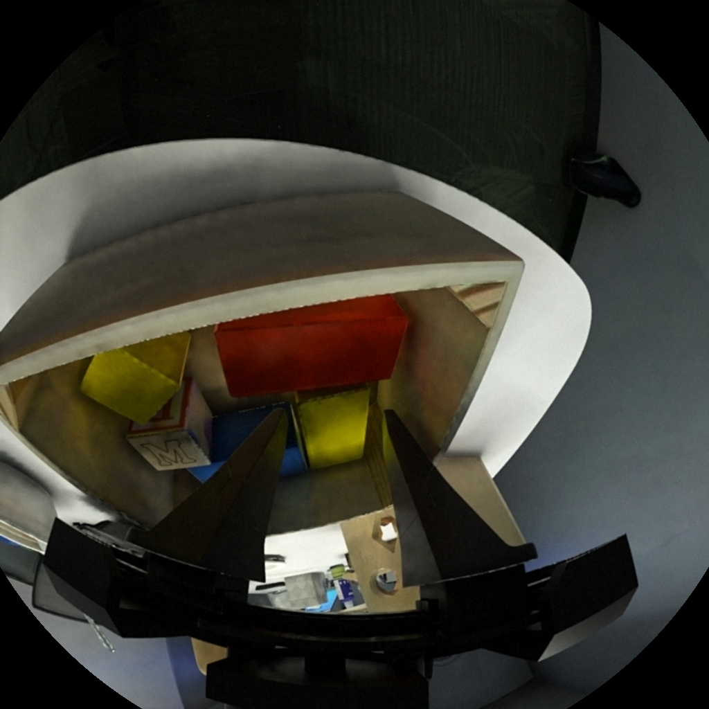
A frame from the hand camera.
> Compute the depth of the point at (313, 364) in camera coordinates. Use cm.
9.0 centimetres.
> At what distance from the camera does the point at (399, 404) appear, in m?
0.126 metres.
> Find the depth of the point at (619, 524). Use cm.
88.3 centimetres.
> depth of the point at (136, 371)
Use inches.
2.7 inches.
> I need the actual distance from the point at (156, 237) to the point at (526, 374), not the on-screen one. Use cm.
26.1 centimetres.
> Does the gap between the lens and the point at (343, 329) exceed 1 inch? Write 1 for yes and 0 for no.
1
